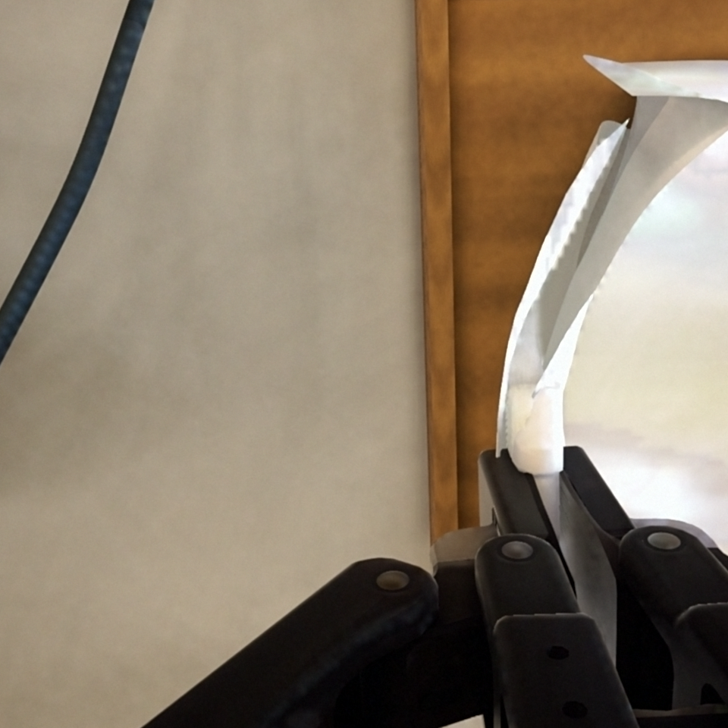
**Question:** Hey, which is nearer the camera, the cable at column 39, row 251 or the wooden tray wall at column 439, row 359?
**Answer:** The cable

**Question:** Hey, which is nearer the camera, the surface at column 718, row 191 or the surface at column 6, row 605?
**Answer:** The surface at column 718, row 191

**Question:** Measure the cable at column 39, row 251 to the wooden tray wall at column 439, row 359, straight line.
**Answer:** 0.137 m

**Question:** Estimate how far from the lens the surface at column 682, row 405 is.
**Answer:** 0.316 m

